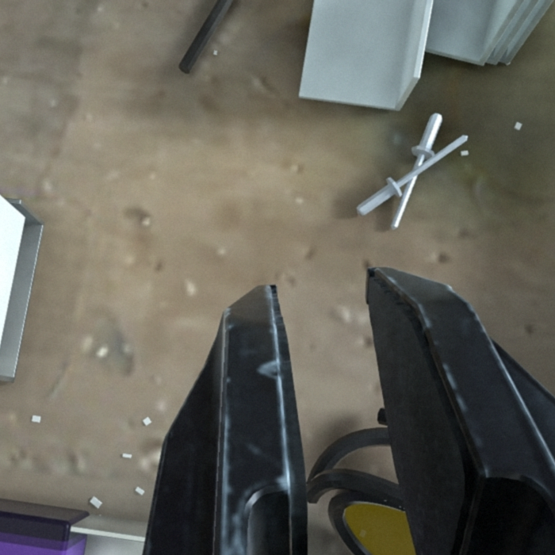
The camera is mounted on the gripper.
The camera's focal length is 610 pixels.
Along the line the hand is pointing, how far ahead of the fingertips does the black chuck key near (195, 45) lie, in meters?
Roughly 0.131 m ahead of the tips.
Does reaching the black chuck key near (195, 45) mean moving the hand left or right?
Confirmed: left.
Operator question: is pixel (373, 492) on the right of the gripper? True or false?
True.
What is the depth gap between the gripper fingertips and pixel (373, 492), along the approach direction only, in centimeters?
That'd be 0.9 cm.
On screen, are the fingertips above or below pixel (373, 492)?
In the photo, the fingertips are above pixel (373, 492).
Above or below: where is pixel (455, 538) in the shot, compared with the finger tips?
Pixel (455, 538) appears below the finger tips in the shot.
